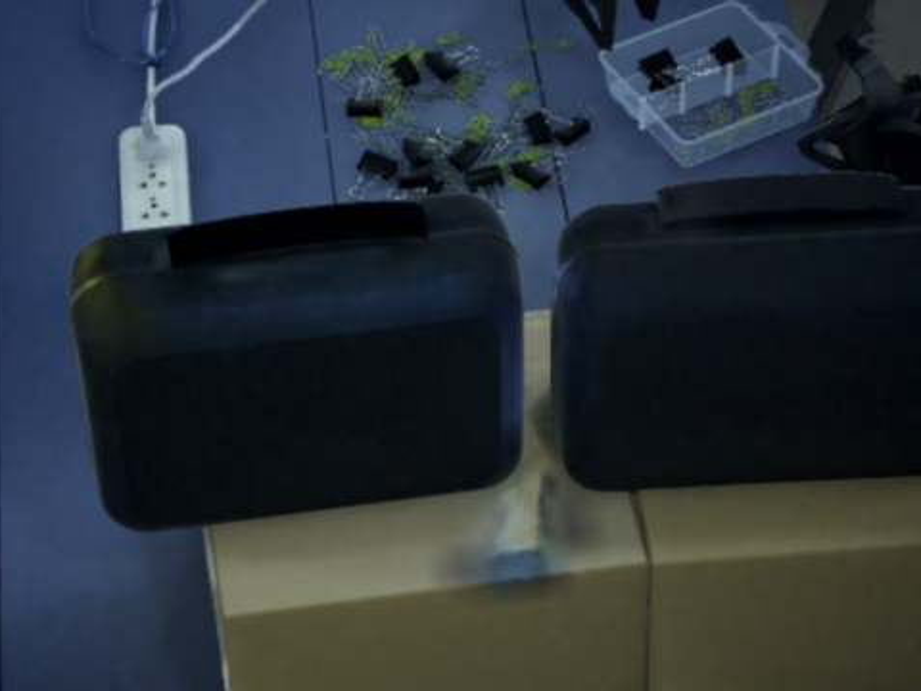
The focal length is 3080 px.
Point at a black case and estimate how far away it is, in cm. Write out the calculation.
Location: (196, 333)
Opposite edges: (78, 390), (523, 330)
Apparent size = sqrt((523 - 78)^2 + (390 - 330)^2) = 449 px
Physical size ≈ 31.2 cm
Depth = focal length * physical size / apparent size = 3080 * 31.2 / 449 = 214.0 cm
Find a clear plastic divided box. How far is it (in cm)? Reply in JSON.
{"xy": [693, 41], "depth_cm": 284.4}
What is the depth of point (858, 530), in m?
2.212
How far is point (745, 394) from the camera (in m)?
2.167
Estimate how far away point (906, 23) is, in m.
4.044
